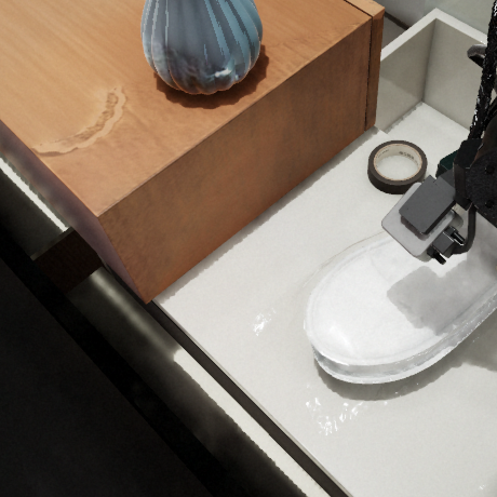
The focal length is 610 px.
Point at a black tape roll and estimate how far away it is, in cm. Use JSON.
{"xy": [387, 186], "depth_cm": 64.4}
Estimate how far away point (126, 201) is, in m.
0.503
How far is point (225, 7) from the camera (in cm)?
47.8
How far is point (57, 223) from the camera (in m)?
0.681
